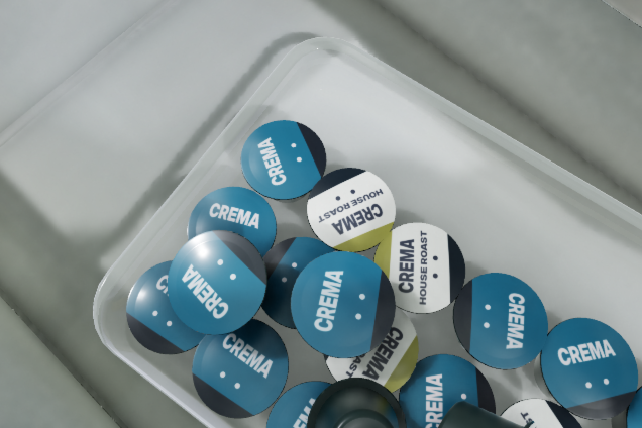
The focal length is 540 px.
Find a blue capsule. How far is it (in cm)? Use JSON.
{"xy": [516, 316], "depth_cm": 21.9}
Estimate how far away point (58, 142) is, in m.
0.279
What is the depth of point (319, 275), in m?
0.200
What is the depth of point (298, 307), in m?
0.197
